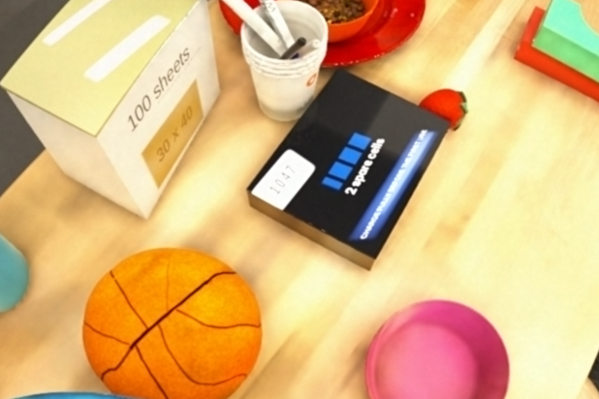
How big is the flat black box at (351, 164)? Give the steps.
Actual size ≈ 13.1 cm
Opposite edges: (290, 130), (411, 198)
Size in pixels = √((411 - 290)² + (198 - 130)²) = 139 px
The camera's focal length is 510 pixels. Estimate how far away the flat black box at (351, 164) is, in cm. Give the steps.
Distance from the camera = focal length · actual size / size in pixels = 510 · 13.1 / 139 = 48.1 cm
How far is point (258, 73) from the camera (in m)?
0.461
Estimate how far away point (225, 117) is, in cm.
52.6
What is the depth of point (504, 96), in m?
0.578
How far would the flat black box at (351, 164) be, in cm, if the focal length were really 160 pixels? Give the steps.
Distance from the camera = focal length · actual size / size in pixels = 160 · 13.1 / 139 = 15.1 cm
